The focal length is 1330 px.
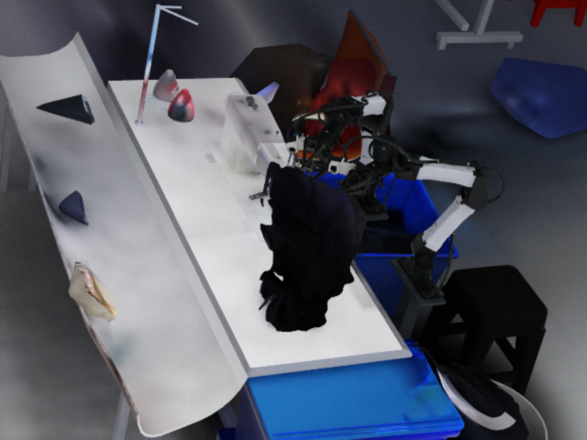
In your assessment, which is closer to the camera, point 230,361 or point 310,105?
point 230,361

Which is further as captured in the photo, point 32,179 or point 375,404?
point 32,179

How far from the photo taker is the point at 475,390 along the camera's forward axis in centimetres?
418.9

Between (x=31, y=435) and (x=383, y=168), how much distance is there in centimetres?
149.3

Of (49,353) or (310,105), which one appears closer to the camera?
(49,353)

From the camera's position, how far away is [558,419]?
502.3 centimetres

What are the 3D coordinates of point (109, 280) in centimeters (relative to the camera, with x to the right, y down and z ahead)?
(-58.0, 19.0, 420.9)

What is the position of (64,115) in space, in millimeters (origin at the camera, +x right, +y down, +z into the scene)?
(-795, -362, 4635)

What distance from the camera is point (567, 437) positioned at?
4.952 metres

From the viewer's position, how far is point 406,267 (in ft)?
14.154

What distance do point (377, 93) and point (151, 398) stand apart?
120.3 cm

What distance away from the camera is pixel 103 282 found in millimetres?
4192

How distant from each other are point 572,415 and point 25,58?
8.215 ft

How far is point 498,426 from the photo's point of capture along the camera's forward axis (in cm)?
400.2

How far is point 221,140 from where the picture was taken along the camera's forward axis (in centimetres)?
464.5

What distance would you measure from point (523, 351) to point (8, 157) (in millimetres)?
2153

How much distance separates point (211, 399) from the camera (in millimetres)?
3854
